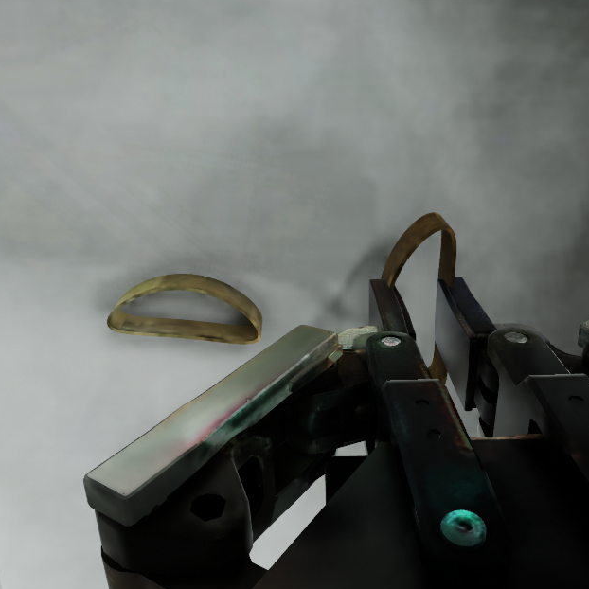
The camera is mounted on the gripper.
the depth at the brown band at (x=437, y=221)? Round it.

about 16 cm

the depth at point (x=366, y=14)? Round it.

about 17 cm

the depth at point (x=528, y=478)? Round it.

about 9 cm

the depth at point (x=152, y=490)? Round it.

about 8 cm

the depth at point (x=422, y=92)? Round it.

about 18 cm

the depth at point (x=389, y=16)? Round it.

about 17 cm

